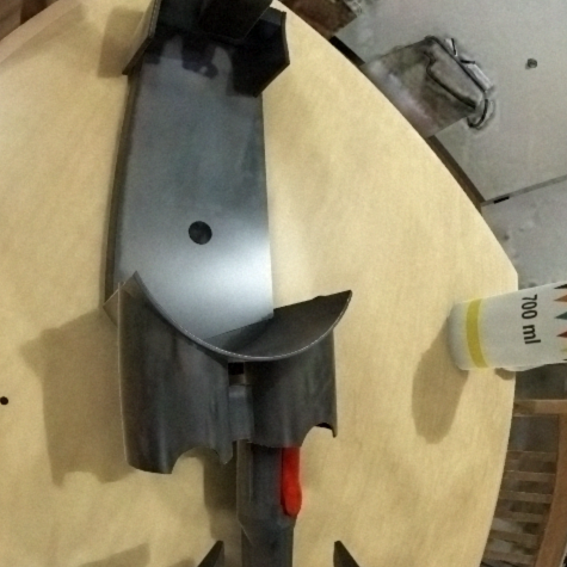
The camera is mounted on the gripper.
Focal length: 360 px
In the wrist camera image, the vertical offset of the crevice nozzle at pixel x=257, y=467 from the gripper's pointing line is 3.4 cm up.
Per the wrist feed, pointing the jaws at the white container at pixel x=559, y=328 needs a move up.
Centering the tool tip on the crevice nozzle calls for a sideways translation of 1.1 cm left.
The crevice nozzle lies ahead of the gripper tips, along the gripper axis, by 3.1 cm.
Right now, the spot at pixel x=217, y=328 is 12.0 cm from the gripper tips.
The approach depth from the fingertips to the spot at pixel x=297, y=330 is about 2.7 cm.
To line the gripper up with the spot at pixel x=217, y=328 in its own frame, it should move 3.4 cm left and 10.7 cm up.
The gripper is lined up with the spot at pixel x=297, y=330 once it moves 0.9 cm right and 10.6 cm up.
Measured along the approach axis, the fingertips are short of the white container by 11.1 cm.
